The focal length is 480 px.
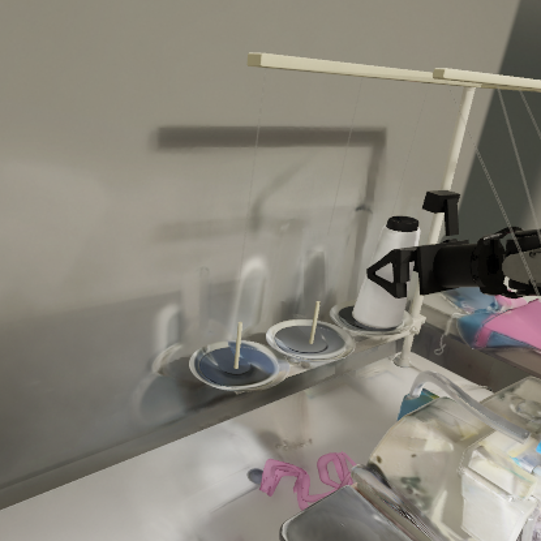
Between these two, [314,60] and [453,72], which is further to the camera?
[314,60]

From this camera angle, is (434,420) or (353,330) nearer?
(434,420)

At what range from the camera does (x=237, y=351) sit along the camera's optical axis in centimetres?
63.2

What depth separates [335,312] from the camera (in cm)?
86.2

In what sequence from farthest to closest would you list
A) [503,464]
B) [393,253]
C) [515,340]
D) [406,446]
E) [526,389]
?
[515,340] > [393,253] > [526,389] > [406,446] > [503,464]

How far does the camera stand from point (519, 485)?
31.7 centimetres

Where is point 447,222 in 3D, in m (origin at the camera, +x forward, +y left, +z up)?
(0.673, -0.232, 0.060)

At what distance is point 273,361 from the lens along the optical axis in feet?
2.196

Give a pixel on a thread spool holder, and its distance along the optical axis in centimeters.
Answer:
(222, 370), 63.3 centimeters

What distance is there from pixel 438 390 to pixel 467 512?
51.0 cm

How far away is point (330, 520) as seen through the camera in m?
0.417

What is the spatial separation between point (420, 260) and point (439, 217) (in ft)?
0.565

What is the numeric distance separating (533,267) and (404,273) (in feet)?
0.534

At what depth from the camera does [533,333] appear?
98.2 centimetres

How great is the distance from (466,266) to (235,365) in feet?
1.052

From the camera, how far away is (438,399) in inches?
16.75

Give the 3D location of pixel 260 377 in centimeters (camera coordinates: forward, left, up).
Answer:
(62.6, 1.5, -14.3)

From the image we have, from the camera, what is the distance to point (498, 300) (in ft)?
3.453

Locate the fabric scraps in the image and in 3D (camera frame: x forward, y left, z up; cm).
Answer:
(475, 321), at (101.2, -41.0, -10.8)
